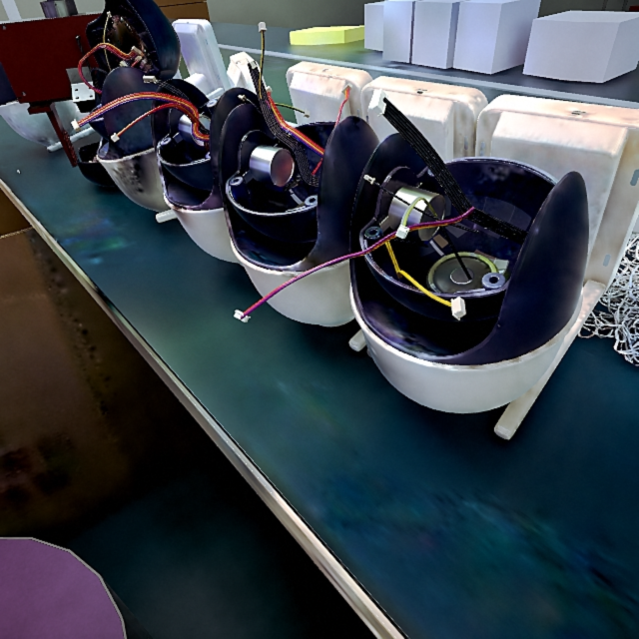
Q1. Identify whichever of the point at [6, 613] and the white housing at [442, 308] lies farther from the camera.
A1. the point at [6, 613]

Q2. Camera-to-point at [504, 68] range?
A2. 41.8 inches

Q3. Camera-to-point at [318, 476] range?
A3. 10.6 inches

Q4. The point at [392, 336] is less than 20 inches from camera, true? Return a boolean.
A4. true

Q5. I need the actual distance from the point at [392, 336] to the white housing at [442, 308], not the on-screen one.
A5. 1.5 inches

